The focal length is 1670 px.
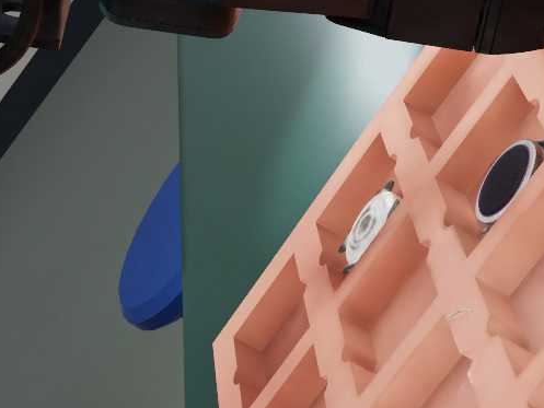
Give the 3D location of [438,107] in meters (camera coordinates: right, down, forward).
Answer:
(0.085, -0.049, 0.856)

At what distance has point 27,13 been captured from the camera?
57.0cm

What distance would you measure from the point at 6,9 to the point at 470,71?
304mm

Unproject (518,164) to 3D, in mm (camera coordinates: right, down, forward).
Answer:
(106, -17, 715)

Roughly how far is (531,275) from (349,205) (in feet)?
0.69

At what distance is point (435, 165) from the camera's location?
773 millimetres

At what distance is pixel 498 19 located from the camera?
0.55 meters

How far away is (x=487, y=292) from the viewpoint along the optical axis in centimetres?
67.3

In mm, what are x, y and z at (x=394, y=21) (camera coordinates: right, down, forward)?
(40, -60, 550)

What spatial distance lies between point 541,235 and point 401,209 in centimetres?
11.9

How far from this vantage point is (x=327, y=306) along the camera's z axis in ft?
2.64

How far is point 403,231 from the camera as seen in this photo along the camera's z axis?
77.7cm

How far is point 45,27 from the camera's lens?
58.6cm

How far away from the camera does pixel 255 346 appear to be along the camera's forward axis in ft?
2.98

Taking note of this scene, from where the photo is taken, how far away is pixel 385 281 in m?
0.79
